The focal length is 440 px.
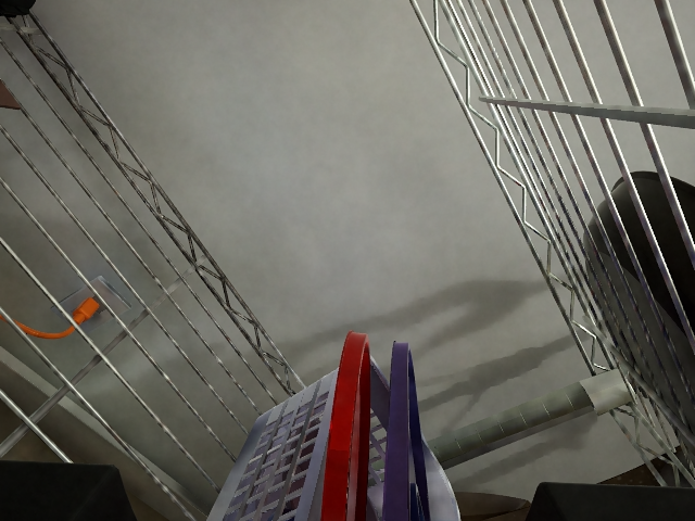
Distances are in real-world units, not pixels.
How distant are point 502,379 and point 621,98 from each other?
1.813 ft

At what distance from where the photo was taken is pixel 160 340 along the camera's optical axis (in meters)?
0.837

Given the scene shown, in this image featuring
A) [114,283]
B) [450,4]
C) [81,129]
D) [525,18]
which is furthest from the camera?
[114,283]

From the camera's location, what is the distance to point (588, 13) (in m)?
0.585

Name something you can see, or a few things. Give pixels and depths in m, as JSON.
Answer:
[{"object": "plastic basket", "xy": [244, 483], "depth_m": 0.331}, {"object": "round red lid", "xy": [345, 456], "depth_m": 0.203}]

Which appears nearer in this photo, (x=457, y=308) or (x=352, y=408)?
(x=352, y=408)

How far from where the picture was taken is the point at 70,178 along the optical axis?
0.681 metres

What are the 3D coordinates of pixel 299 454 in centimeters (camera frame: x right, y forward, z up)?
(-3.2, 28.9, -12.7)

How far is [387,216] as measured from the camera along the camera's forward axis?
72.2 centimetres

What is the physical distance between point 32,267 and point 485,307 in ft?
2.637

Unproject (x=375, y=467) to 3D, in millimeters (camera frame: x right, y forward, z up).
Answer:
(33, 521, -245)

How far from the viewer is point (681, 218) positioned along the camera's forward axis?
0.529ft

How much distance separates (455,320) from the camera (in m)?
0.828

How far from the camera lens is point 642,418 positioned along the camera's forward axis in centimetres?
42.0

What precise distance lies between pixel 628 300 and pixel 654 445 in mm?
981

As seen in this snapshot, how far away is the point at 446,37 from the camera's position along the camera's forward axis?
595 mm

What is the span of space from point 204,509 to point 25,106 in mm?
935

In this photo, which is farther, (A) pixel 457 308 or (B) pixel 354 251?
(A) pixel 457 308
